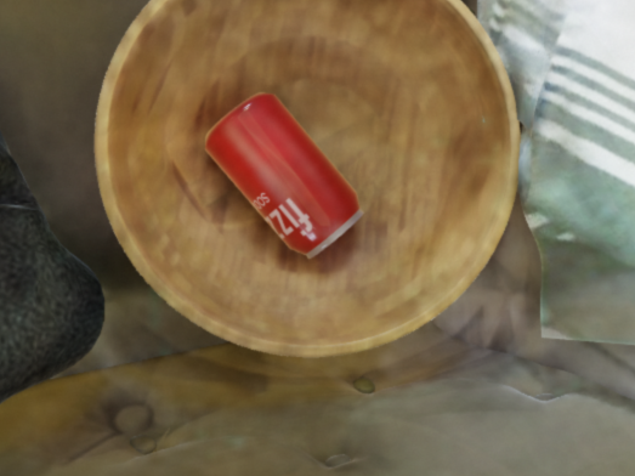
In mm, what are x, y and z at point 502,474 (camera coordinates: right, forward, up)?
(104, 401, -131)

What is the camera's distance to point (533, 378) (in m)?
0.524

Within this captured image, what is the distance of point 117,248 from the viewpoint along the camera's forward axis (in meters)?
0.580

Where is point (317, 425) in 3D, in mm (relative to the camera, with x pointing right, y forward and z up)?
(3, 474, -118)

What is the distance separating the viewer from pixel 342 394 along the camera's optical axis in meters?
0.537

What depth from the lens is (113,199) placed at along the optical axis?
0.473 m

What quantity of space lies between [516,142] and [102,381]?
0.347 metres

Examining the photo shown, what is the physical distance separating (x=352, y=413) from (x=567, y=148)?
22.2 cm

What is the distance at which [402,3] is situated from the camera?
0.516m

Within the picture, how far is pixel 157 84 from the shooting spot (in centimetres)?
52.3

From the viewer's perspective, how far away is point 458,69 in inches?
20.69

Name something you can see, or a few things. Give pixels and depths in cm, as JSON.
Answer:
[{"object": "red soda can", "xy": [270, 179], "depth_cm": 53.3}]

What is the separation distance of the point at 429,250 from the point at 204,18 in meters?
0.234

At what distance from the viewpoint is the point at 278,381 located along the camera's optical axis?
0.565 meters
